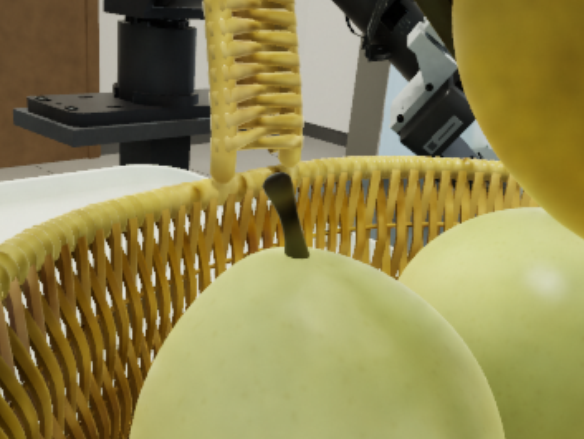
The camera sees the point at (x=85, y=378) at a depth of 14.8 cm.
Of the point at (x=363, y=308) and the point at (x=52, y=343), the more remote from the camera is the point at (x=52, y=343).
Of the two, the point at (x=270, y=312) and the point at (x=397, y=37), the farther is the point at (x=397, y=37).
